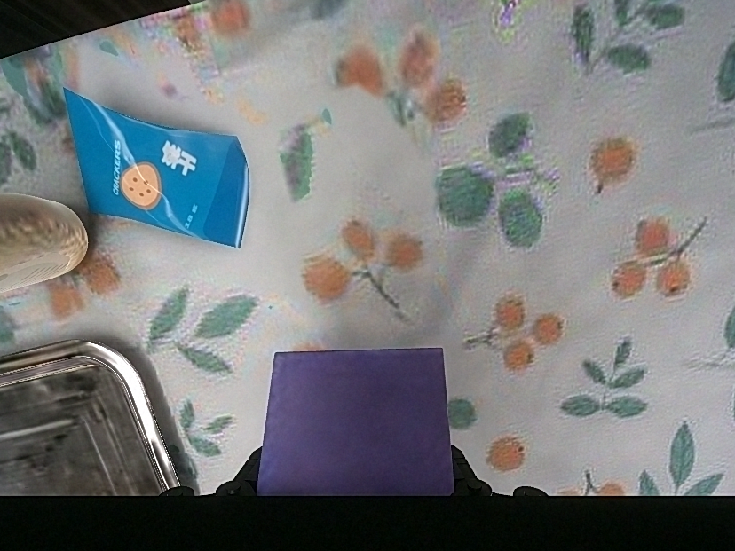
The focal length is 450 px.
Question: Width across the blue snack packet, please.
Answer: To grasp the blue snack packet, the gripper must open about 0.055m.

